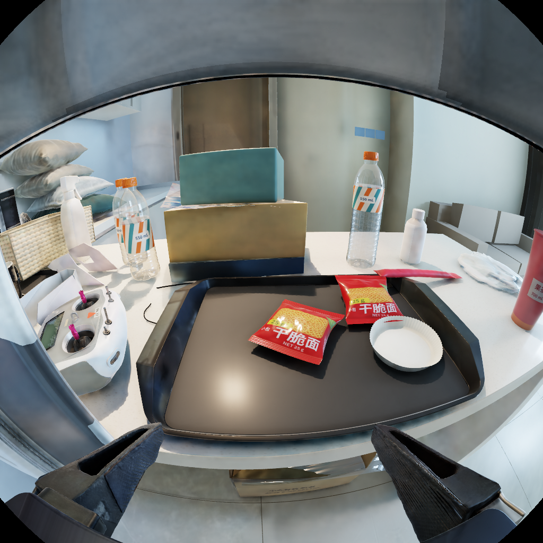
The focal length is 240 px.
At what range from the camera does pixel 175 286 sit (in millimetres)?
443

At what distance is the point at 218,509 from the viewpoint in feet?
1.947

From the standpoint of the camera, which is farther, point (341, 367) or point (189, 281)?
point (189, 281)

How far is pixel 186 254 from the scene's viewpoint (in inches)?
17.59

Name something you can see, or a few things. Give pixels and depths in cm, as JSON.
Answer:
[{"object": "paper dish", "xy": [419, 342], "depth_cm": 28.4}, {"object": "green box", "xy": [199, 177], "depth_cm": 45.4}, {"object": "water bottle", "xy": [373, 192], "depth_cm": 42.1}]

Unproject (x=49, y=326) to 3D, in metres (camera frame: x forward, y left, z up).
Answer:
(0.240, 0.319, -0.079)

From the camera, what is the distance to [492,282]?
410 millimetres

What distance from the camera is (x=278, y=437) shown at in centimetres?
17.4

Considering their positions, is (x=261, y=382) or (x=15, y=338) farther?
(x=261, y=382)

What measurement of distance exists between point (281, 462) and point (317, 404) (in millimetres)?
70

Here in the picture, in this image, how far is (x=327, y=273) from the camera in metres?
0.482

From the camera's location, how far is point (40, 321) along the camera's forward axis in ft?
0.867

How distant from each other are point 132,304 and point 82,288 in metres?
0.180

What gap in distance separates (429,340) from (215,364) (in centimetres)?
28.8

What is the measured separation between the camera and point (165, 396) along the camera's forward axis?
0.215 metres

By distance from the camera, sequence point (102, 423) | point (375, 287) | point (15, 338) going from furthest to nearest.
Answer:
point (375, 287), point (102, 423), point (15, 338)

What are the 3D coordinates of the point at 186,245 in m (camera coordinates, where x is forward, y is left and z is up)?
(0.440, 0.161, 0.049)

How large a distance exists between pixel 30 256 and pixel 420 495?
804 mm
